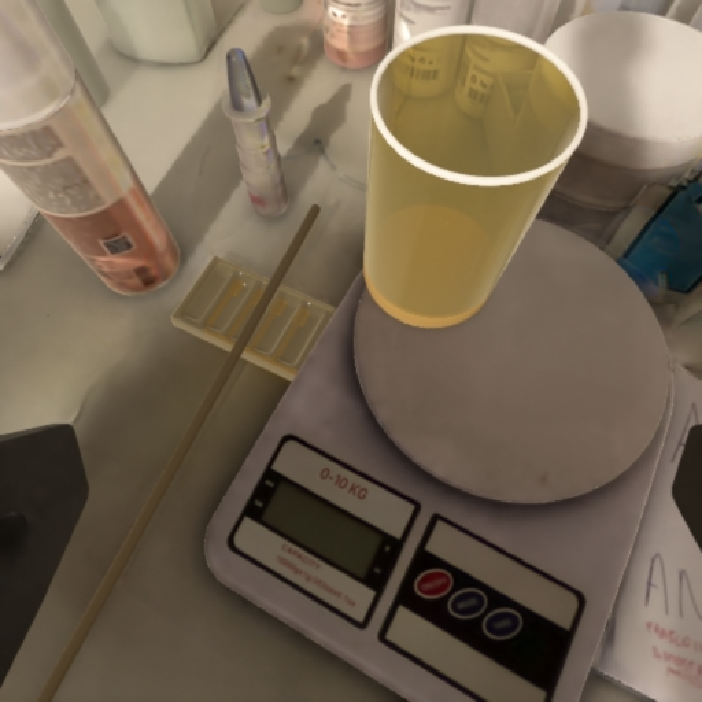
[request] Depth reading at the long thin brown rod at pixel x=246, y=336?
[reply] About 254 mm
[request] Depth reading at the slim tube container at pixel x=255, y=136?
[reply] About 246 mm
[request] Depth reading at the yellow cup at pixel x=472, y=177?
[reply] About 135 mm
[request] Depth reading at point x=113, y=88?
[reply] About 350 mm
[request] Depth reading at point x=621, y=51?
[reply] About 235 mm
